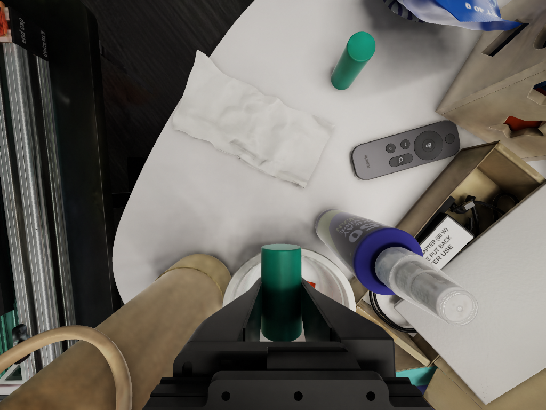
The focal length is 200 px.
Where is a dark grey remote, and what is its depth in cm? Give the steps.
Pixel: (367, 166)
Opposite edges: (353, 165), (459, 135)
Apparent size = √((459 − 353)² + (165 − 135)²) = 110 px
Real size ≈ 14.5 cm
Distance from the camera = focal length × real size ÷ apparent size = 200 × 14.5 ÷ 110 = 26.4 cm
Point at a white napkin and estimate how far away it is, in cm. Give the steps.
Pixel: (279, 139)
Opposite edges: (185, 89), (320, 154)
Apparent size = √((320 − 185)² + (154 − 89)²) = 150 px
Real size ≈ 20.1 cm
Distance from the camera = focal length × real size ÷ apparent size = 200 × 20.1 ÷ 150 = 26.8 cm
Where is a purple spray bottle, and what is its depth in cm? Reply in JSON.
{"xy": [360, 252], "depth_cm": 14.1}
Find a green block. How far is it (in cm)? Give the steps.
Pixel: (274, 265)
Opposite edges: (261, 292), (301, 292)
Apparent size = 301 − 261 = 40 px
Real size ≈ 2.7 cm
Distance from the camera = focal length × real size ÷ apparent size = 200 × 2.7 ÷ 40 = 13.5 cm
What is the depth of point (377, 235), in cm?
14.0
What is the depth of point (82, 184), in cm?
27.2
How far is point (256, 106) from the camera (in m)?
0.262
